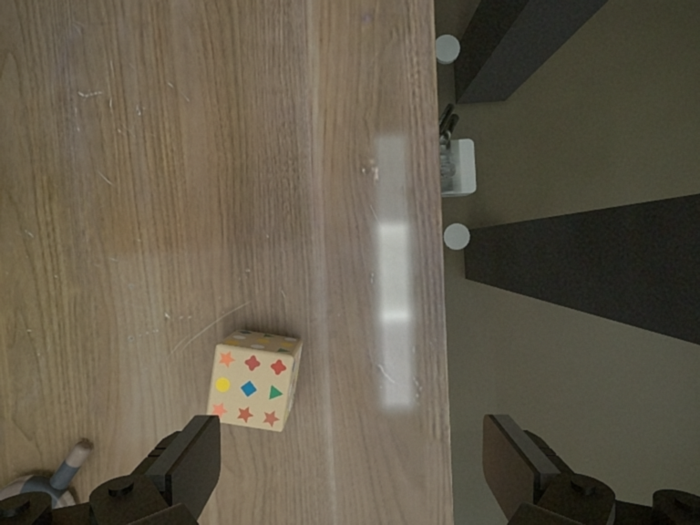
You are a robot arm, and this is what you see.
* **camera-to-pixel (x=561, y=33) distance:** 0.821 metres.
* **pixel (x=620, y=156) depth:** 1.210 metres.
* **sensor-to-pixel (x=512, y=225) distance:** 0.836 metres.
* **estimated depth of the multicoloured puzzle cube @ (x=267, y=377):** 0.306 metres.
